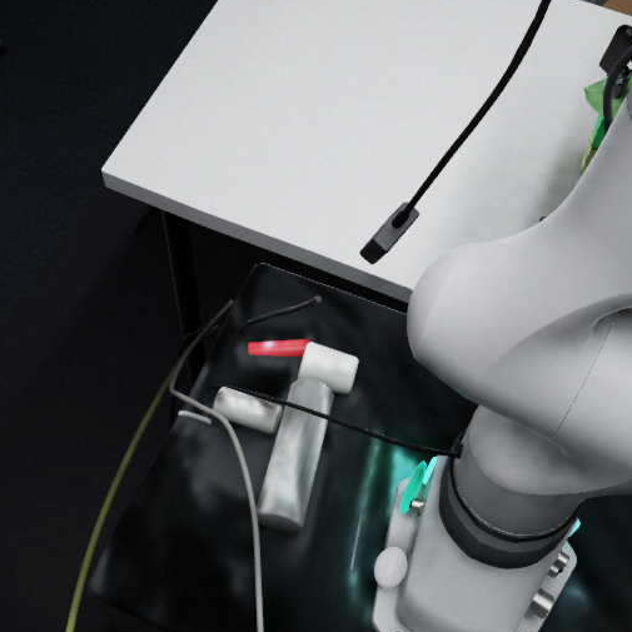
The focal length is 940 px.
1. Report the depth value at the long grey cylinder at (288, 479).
0.93 metres
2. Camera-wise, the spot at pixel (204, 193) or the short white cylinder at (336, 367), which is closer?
the short white cylinder at (336, 367)
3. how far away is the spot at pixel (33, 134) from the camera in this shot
2.22 metres
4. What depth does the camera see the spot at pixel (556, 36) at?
1.40 metres
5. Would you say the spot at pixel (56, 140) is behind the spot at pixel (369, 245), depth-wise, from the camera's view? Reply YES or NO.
YES
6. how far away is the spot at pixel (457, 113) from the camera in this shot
1.31 metres
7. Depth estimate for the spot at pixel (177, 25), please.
2.42 metres
